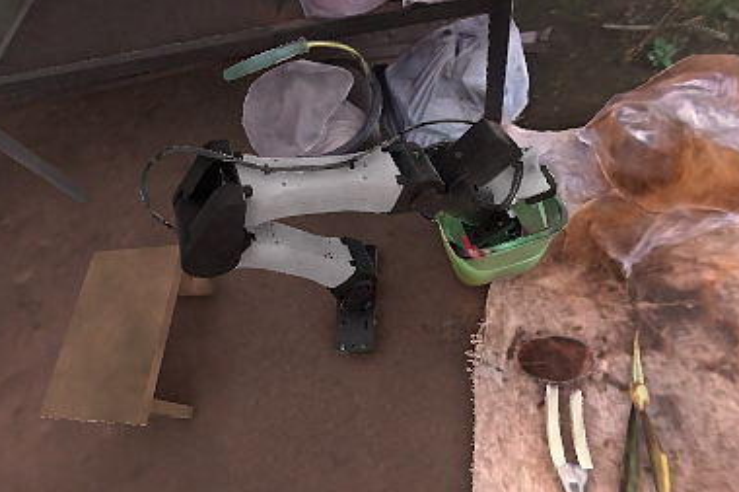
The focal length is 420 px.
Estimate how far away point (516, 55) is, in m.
0.757
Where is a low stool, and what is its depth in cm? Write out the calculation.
Pixel: (96, 368)
Endpoints: (114, 421), (147, 247)
Span in pixels = sqrt((147 - 114)^2 + (421 - 247)^2) = 177 px
Real span: about 29.9 cm
Depth = focal length * real span / span in pixels = 420 * 29.9 / 177 = 70.9 cm
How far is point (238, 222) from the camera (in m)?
0.411
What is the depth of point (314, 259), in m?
0.561
